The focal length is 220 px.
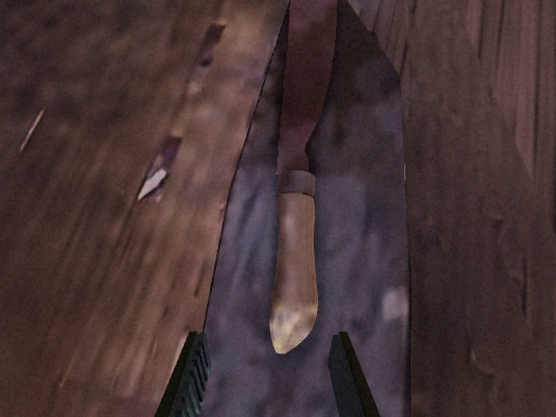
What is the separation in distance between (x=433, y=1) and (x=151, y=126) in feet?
1.849

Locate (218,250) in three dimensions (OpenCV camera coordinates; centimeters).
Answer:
(-6.0, 4.2, 21.2)

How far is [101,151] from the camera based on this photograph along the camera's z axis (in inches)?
14.01

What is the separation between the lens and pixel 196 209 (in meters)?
0.328

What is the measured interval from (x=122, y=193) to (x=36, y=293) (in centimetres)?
18.4

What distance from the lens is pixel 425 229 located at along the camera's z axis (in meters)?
0.316

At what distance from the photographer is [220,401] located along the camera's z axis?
0.579 feet

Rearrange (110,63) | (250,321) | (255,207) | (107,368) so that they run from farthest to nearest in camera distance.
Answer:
(110,63) > (107,368) > (255,207) > (250,321)

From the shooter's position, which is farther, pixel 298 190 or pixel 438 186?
pixel 438 186

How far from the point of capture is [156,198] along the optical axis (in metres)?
0.333

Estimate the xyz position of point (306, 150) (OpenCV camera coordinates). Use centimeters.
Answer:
(2.9, -6.2, 23.6)

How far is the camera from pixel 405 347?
187mm

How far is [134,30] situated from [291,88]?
16.09 inches

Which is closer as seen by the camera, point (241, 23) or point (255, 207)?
point (255, 207)

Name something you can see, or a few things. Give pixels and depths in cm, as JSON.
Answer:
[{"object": "machete", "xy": [301, 93], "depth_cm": 24.1}]

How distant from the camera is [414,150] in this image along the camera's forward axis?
1.143ft

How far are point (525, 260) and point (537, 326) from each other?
0.081 meters

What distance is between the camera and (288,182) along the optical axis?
19.9cm
